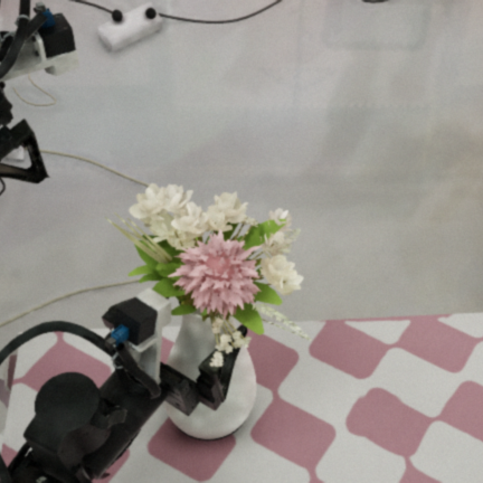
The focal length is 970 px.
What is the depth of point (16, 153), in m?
2.50
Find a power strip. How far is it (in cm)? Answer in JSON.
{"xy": [112, 45], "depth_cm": 283.9}
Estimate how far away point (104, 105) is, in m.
2.69
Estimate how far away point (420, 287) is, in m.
2.30
